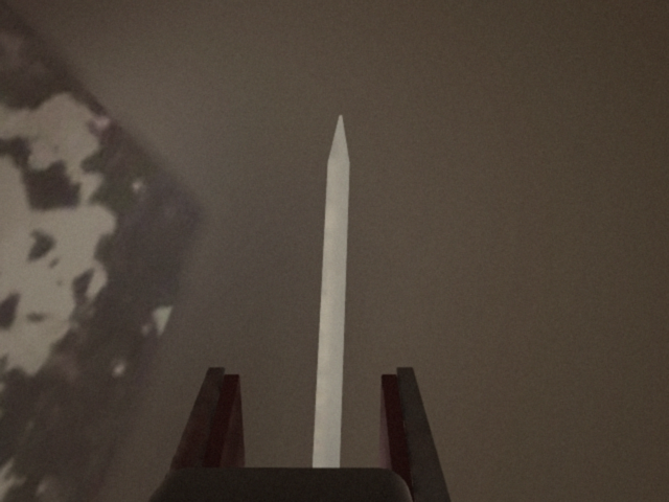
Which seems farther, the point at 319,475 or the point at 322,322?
the point at 322,322

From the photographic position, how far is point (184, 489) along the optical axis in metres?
0.061

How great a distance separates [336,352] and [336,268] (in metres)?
0.022

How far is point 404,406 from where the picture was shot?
133 mm

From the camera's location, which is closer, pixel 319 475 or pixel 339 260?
pixel 319 475

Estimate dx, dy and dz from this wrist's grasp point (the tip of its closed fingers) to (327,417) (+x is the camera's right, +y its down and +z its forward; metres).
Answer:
(0.003, 0.003, 0.012)

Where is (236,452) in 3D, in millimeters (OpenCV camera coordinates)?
(-19, 39, 140)

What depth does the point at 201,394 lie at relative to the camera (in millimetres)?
136

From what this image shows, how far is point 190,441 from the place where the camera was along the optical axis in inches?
4.87

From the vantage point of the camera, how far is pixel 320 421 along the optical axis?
0.162 meters

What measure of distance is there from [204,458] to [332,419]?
0.153 feet

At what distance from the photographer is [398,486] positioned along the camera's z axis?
6.3 cm

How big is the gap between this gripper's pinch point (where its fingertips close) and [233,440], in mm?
20

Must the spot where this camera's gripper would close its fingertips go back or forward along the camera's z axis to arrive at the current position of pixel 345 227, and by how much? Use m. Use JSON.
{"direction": "forward", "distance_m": 0.037}

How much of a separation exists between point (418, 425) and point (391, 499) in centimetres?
7.1

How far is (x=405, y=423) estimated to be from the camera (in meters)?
0.129

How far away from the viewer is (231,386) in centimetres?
14.0

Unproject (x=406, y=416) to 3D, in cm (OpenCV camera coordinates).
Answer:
(1.3, 3.0, 13.0)

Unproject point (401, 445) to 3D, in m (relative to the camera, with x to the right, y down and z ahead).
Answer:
(0.012, 0.034, 0.124)

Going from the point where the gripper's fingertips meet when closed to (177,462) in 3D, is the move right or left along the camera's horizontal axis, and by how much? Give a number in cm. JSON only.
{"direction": "left", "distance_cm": 2.1}

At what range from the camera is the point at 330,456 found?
0.158m

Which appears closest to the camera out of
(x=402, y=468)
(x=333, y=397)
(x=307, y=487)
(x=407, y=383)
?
(x=307, y=487)

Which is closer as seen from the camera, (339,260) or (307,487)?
(307,487)

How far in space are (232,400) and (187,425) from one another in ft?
0.036

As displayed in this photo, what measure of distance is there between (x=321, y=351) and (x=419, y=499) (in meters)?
0.063

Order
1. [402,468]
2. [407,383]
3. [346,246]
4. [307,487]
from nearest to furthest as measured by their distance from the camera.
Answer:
1. [307,487]
2. [402,468]
3. [407,383]
4. [346,246]
